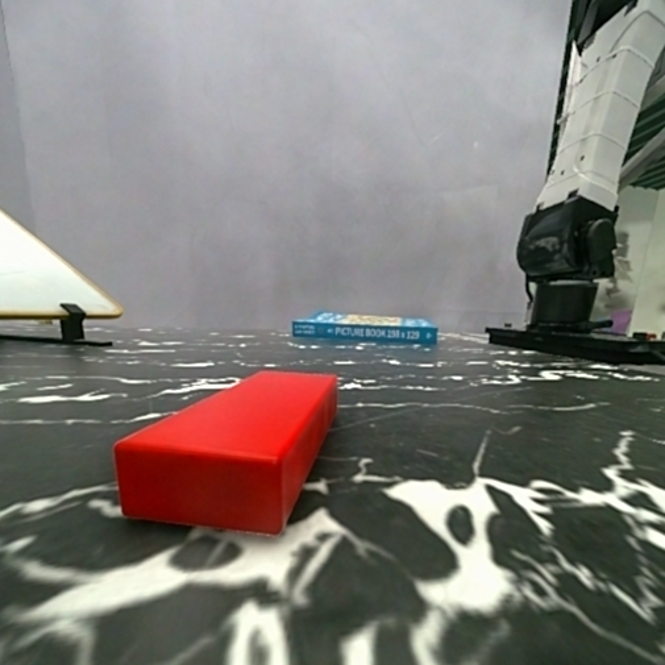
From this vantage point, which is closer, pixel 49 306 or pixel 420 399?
pixel 420 399

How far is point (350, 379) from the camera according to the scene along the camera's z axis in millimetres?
150

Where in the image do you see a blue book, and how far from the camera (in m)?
[312, 328], 0.385 m

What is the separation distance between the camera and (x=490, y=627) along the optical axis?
0.028 meters

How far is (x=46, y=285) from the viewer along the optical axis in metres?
0.273

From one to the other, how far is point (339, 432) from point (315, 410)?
24 mm

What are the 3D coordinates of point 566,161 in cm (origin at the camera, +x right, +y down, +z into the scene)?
(27.0, -18.5, 32.1)

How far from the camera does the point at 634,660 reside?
24 millimetres

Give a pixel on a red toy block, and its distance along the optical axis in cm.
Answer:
[277, 427], 5.2 cm

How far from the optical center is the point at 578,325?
300 mm

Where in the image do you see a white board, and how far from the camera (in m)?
(9, 267), 0.266 m

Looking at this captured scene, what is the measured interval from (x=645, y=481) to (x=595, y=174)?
374mm

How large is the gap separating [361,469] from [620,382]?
0.649ft

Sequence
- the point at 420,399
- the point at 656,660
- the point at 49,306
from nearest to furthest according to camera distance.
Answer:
the point at 656,660, the point at 420,399, the point at 49,306

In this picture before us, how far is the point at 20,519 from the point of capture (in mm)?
47

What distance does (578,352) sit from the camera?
278mm

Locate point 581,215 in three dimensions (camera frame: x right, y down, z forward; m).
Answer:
(0.269, -0.117, 0.293)

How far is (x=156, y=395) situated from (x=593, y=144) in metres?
0.455

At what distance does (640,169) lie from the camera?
1.712 feet

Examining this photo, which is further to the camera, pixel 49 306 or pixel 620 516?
pixel 49 306
